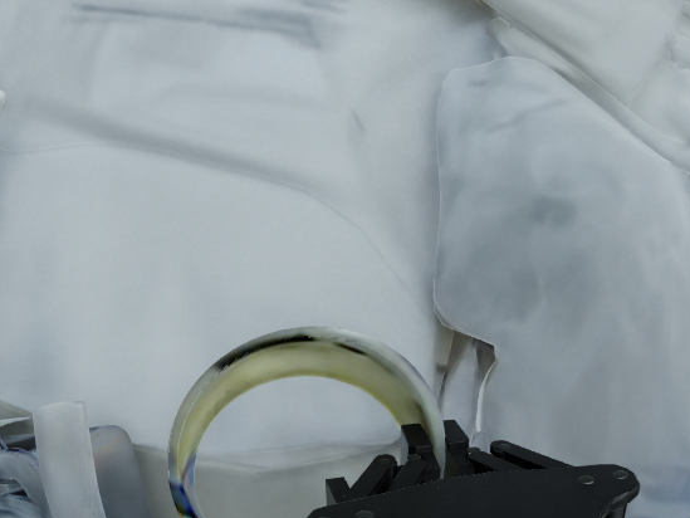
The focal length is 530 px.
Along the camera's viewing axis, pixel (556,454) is 0.216 meters out.
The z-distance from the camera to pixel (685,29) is 0.323 meters.
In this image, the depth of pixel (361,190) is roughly 0.322 meters.
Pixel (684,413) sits 0.182 meters from the camera.
